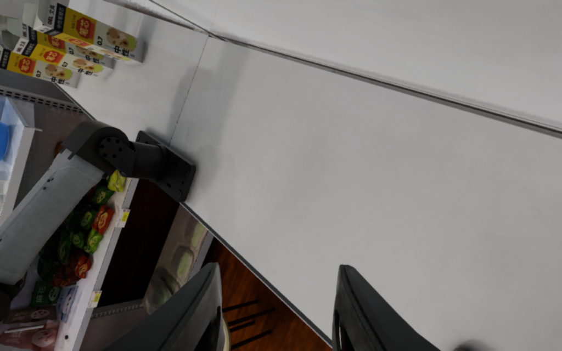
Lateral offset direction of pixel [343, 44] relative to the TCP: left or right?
Right.
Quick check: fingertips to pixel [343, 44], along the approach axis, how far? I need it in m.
0.224 meters.
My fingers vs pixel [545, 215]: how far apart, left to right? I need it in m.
0.211 meters right.
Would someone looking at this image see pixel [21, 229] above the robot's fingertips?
Yes.
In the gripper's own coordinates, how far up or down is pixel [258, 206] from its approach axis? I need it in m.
0.169 meters down.
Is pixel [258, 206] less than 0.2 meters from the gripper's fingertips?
No.
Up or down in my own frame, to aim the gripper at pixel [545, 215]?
Down.
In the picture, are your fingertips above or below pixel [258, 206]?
Below.
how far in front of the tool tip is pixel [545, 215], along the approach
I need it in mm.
149 millimeters.
